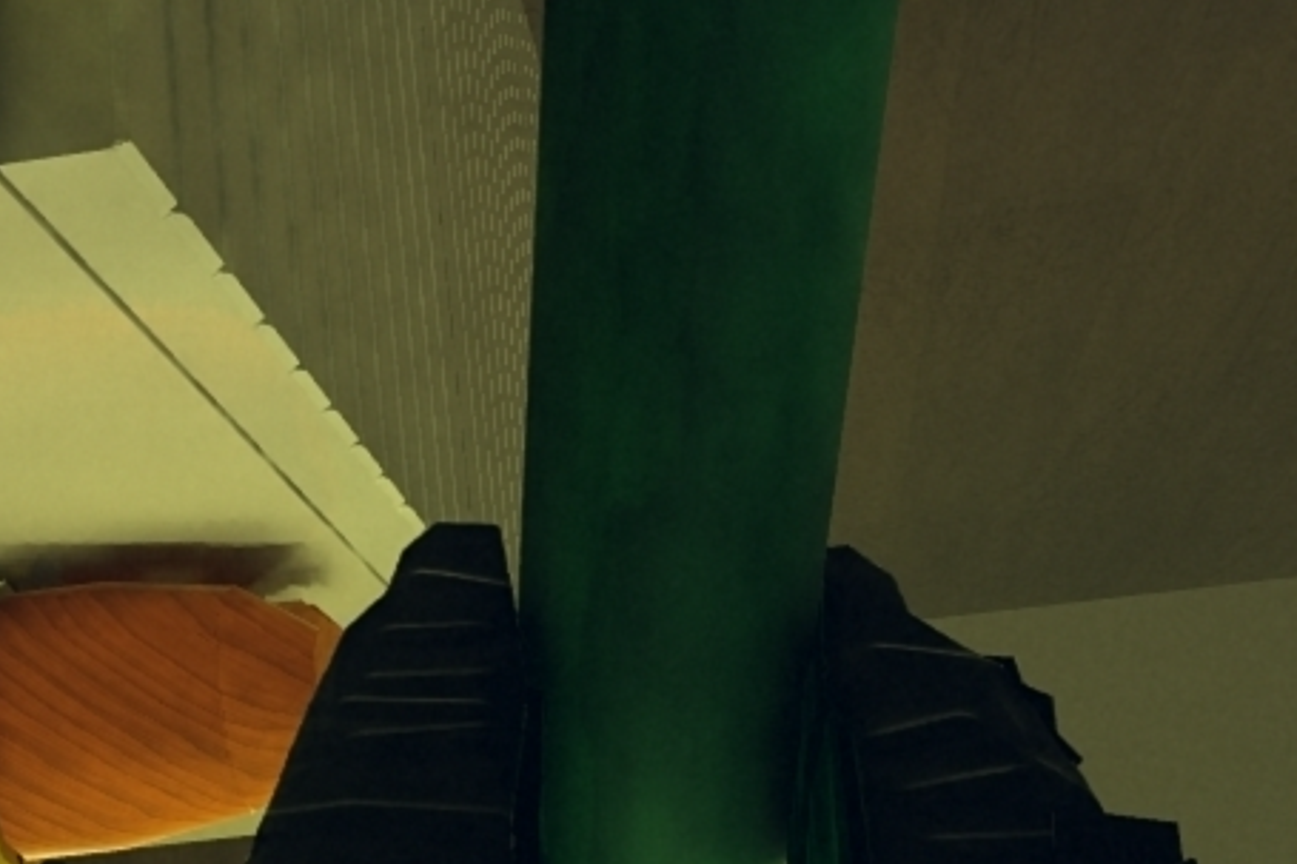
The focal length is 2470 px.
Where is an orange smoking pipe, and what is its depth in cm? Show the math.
Pixel: (101, 748)
Opposite edges: (147, 582), (175, 834)
Size in pixels = sqrt((175 - 147)**2 + (834 - 582)**2) = 254 px
Actual size ~ 4.8 cm
Distance = focal length * actual size / size in pixels = 2470 * 4.8 / 254 = 46.7 cm
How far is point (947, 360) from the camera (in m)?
2.042
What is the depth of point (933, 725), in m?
0.094
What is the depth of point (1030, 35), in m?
1.392
